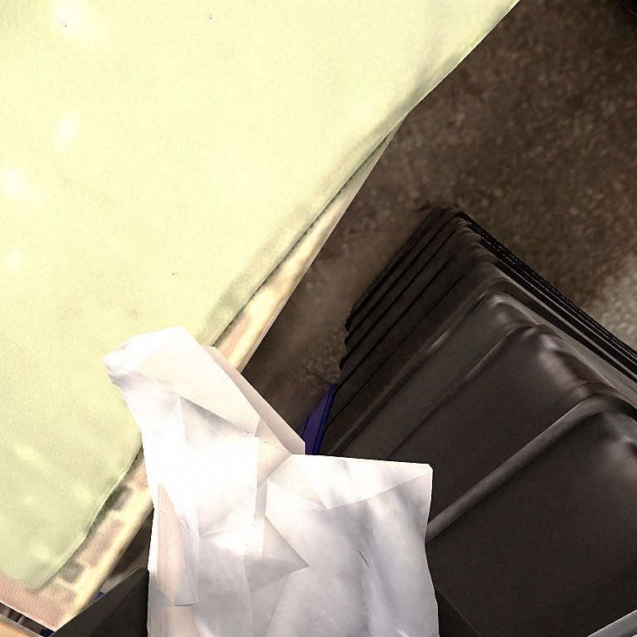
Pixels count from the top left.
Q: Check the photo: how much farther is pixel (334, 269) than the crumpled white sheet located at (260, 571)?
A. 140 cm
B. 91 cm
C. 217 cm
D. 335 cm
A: B
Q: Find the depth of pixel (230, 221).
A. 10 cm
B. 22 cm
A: B
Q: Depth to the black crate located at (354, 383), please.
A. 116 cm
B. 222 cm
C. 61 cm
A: C
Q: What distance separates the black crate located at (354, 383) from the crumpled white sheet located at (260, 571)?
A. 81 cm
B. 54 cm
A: B
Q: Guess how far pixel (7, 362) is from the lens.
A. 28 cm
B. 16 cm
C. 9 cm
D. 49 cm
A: A
